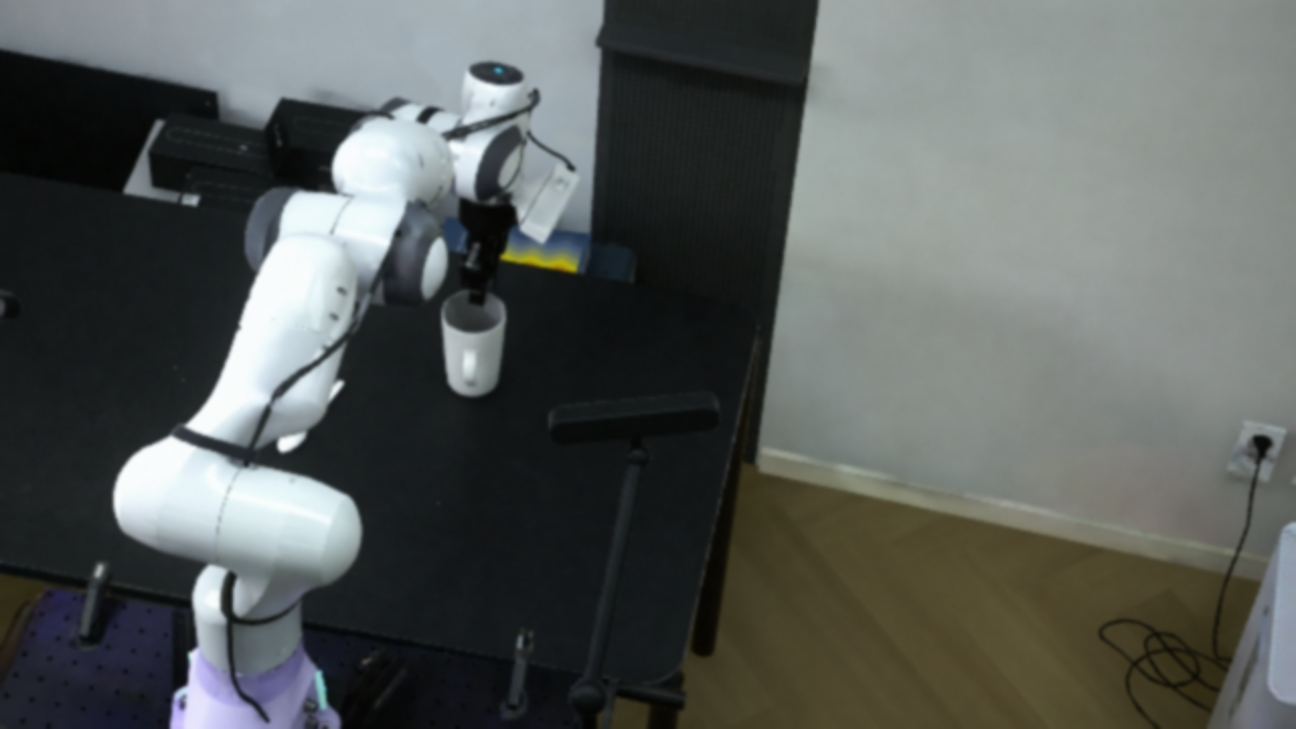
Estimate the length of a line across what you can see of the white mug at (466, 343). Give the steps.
Physical size ≈ 7.6 cm
Edge pixels: (443, 343), (501, 343)
Size in the image = 501 − 443 = 58 px
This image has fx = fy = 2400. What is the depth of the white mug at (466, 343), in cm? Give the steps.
Depth = focal length × physical size / size in the image = 2400 × 7.6 / 58 = 314.5 cm
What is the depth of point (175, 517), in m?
2.388
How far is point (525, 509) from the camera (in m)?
3.093
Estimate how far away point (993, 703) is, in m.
3.856
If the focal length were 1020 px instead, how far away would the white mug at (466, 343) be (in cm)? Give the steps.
Depth = focal length × physical size / size in the image = 1020 × 7.6 / 58 = 133.7 cm
